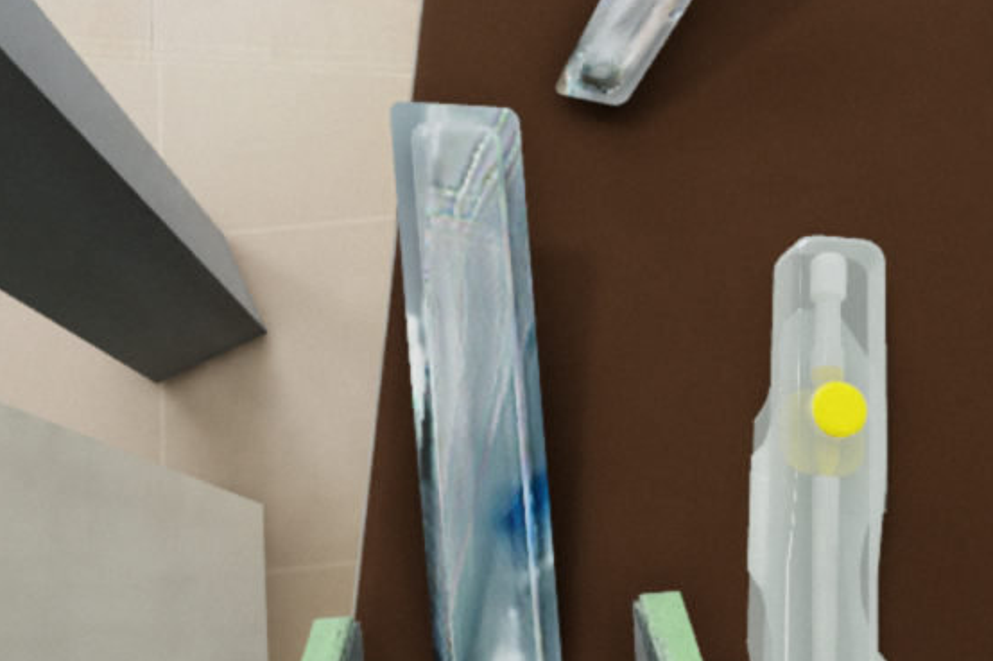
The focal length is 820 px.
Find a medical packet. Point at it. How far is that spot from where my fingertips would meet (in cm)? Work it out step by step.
Where the fingertips would meet: pixel (500, 644), depth ≈ 15.6 cm
Medical packet: pixel (495, 420), depth ≈ 16.6 cm
Ahead = object depth − fingertip depth = 16.6 − 15.6 = 1.0 cm
Right of the fingertips ≈ -0.1 cm
Down from the fingertips ≈ -4.2 cm
Straight-line distance = √(ahead² + right² + down²) = √(1.0² + (-0.1)² + (-4.2)²) = 4.3 cm
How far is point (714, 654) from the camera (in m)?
0.18
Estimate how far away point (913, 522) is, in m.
0.19
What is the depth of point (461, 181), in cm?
16.3
